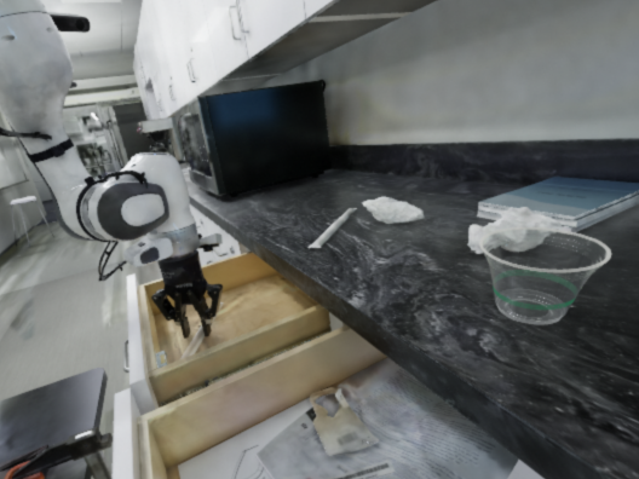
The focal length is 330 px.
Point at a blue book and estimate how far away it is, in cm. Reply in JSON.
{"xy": [581, 196], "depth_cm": 56.9}
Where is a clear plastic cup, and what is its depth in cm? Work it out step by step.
Pixel: (556, 264)
Opposite edges: (545, 227), (545, 323)
Size in pixels = 323 - 227 = 96 px
True size: about 10.0 cm
Depth = focal length * true size / size in pixels = 330 * 10.0 / 96 = 34.4 cm
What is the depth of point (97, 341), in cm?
207.1
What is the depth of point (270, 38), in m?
1.01
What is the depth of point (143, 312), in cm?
63.7
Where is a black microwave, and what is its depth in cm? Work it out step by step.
Pixel: (281, 132)
Opposite edges: (248, 89), (261, 188)
Size in pixels = sqrt((261 - 248)^2 + (188 - 89)^2) = 100 px
True size: about 33.7 cm
Depth = focal length * true size / size in pixels = 330 * 33.7 / 100 = 111.2 cm
